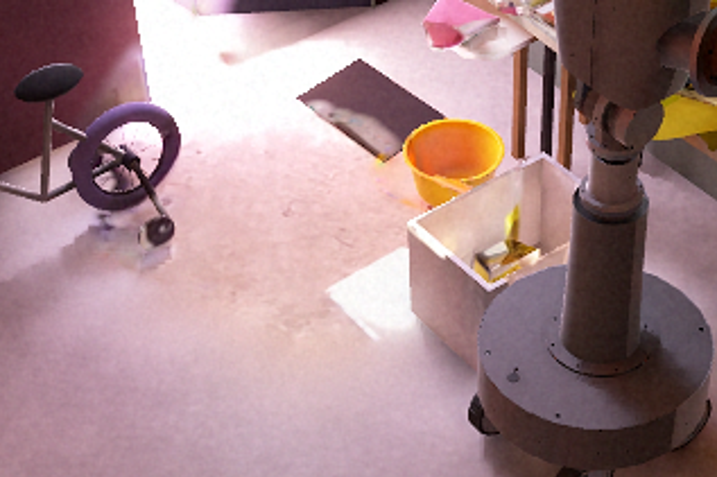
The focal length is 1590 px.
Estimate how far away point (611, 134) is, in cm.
319.0
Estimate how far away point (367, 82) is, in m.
4.989
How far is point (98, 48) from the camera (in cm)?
472.5
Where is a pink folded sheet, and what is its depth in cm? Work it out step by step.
Position in the image: (451, 19)
Edge pixels: (422, 24), (497, 24)
Apparent size = 497 - 422 = 75 px
True size ≈ 19.2 cm
Distance from the camera = focal length · true size / apparent size = 1590 · 19.2 / 75 = 407.0 cm
